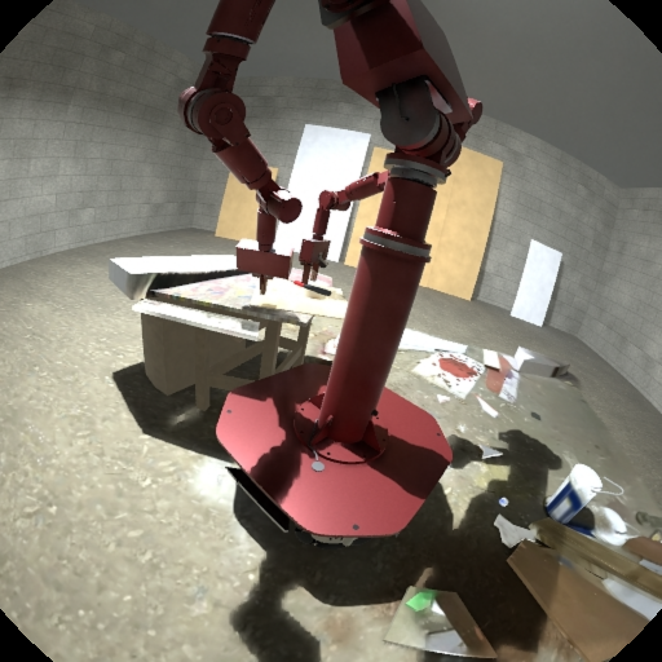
Which is nearer in depth, the spot at pixel (464, 627) or the brown plank at (583, 550)? Answer: Pretty sure it's the spot at pixel (464, 627).
Which is the more faraway one, the spot at pixel (325, 528) or the wide brown board at (543, 565)? Answer: The wide brown board at (543, 565) is the more distant one.
So how far away from us is the spot at pixel (197, 269) in this picture? Answer: About 89.9 centimetres.
Give me the depth of the spot at pixel (360, 321). Answer: That's 56.9 centimetres.
Please report the distance between the lens and the spot at pixel (279, 427). Answer: Looks like 69.7 centimetres.
how far away is the spot at pixel (248, 401) from the camera in this shot Answer: 75.6 centimetres or so.
